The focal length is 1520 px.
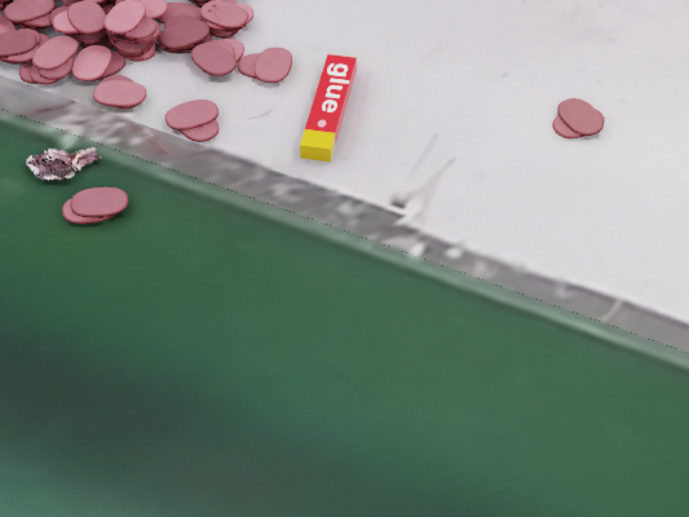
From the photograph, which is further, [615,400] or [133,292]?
[133,292]

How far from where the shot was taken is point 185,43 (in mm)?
1024

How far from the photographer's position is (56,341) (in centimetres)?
86.8

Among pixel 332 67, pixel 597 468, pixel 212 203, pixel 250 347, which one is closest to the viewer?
pixel 597 468

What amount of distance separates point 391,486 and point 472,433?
0.06m

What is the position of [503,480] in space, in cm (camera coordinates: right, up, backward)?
(8.4, -11.7, -80.3)

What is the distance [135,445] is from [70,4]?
36.9 cm

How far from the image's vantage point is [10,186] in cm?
95.1

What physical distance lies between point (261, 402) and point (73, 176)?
213mm

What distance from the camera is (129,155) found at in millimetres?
968

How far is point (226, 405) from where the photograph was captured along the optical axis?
837mm

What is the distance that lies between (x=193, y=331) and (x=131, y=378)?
0.05 m

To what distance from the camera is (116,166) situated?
3.157 feet

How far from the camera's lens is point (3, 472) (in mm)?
810

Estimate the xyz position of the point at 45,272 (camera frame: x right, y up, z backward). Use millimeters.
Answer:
(-177, -8, -904)

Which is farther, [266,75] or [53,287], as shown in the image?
[266,75]

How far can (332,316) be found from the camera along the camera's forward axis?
879mm

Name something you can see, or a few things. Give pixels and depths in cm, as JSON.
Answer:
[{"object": "red glue container", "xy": [335, 67], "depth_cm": 100.4}]
